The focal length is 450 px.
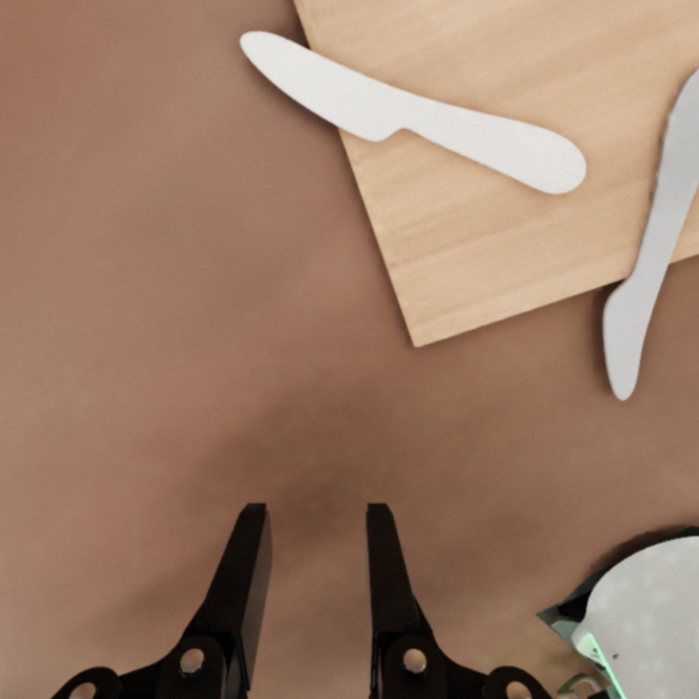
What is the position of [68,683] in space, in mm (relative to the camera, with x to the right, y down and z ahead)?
(-54, 64, 84)

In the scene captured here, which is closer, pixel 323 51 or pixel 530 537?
pixel 323 51

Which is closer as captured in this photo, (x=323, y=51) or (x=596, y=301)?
(x=323, y=51)

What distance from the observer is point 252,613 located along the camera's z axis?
0.351 feet

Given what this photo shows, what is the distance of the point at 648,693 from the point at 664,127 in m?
0.369

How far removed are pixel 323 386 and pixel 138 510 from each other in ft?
0.620

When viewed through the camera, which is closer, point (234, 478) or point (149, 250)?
point (149, 250)

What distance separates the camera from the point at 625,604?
1.122ft

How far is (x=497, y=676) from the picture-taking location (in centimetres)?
8.6

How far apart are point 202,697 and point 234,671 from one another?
0.046 feet

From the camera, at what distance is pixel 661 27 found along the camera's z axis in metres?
0.204

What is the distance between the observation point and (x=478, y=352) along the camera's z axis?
0.960 feet

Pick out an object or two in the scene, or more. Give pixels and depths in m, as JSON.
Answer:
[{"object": "white knife", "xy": [362, 109], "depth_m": 0.215}, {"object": "grey knife", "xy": [686, 133], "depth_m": 0.219}]

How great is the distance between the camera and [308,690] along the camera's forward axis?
46.4 centimetres

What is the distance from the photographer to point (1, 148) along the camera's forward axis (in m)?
0.239

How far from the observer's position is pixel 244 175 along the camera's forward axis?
0.245m

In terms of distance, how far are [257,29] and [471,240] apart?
5.90 inches

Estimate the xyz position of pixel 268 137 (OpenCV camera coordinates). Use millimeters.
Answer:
(-43, -113, 237)
